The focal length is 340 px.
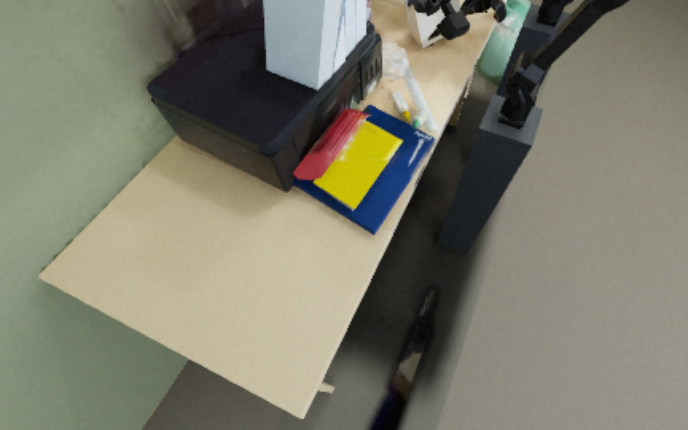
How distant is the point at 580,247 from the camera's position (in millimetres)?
1402

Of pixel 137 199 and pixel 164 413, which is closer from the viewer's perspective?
pixel 137 199

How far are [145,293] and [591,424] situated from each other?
1.447 m

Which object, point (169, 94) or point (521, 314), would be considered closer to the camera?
point (169, 94)

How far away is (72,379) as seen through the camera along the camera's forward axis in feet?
3.067

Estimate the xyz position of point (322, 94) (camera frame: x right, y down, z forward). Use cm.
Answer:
(-3.9, -25.5, 73.4)

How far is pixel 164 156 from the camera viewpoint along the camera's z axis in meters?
0.877

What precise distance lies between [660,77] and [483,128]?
1993 mm

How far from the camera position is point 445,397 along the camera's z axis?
119.0 centimetres

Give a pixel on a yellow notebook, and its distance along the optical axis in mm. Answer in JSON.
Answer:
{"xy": [363, 147], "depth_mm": 784}

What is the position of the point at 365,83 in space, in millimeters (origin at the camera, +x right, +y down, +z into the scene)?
(63, -337, 873)

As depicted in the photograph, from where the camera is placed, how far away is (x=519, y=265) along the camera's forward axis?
1394 millimetres

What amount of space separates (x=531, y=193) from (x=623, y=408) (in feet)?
3.082

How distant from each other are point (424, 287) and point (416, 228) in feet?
0.918

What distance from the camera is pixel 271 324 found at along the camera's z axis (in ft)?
2.146

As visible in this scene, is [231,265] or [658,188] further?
[658,188]

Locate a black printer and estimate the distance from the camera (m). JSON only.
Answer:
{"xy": [249, 128], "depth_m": 0.685}

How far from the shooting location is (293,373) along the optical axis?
1.994ft

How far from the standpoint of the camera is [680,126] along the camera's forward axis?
1669mm
